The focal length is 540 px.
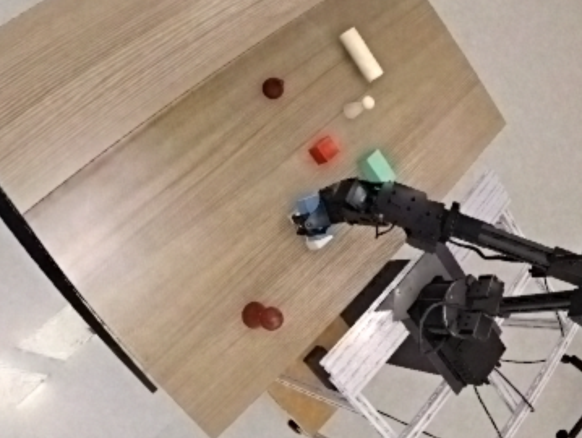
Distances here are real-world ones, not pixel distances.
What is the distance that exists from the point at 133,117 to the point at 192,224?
19.9 centimetres

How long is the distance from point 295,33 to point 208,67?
262mm

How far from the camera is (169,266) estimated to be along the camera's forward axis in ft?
2.28

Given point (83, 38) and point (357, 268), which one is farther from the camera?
point (357, 268)

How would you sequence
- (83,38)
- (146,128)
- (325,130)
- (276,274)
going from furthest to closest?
(325,130) > (276,274) > (146,128) > (83,38)

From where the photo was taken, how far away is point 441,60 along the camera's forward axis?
0.95 m

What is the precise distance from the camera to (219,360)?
715 millimetres

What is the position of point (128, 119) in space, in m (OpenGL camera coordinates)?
(-0.175, 0.105, -0.553)

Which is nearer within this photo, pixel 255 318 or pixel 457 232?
pixel 457 232

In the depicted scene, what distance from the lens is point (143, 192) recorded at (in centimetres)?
68.7

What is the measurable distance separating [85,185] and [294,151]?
0.31 meters

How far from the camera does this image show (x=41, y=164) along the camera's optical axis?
0.51 metres

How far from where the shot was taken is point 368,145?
853 mm

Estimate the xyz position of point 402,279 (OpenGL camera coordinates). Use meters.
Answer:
(0.180, -0.100, -0.856)

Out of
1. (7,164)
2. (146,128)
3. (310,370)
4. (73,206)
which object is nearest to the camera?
(7,164)

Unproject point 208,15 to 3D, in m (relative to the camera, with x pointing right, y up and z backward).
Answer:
(-0.100, 0.241, -0.602)

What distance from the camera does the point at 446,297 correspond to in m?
0.78

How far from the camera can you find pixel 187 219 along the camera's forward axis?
71.1cm

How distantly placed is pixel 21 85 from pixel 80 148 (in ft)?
0.31

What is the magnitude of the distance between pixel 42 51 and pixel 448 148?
2.275 feet

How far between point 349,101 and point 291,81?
0.11m

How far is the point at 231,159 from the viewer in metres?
0.75

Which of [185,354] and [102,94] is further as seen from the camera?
[185,354]
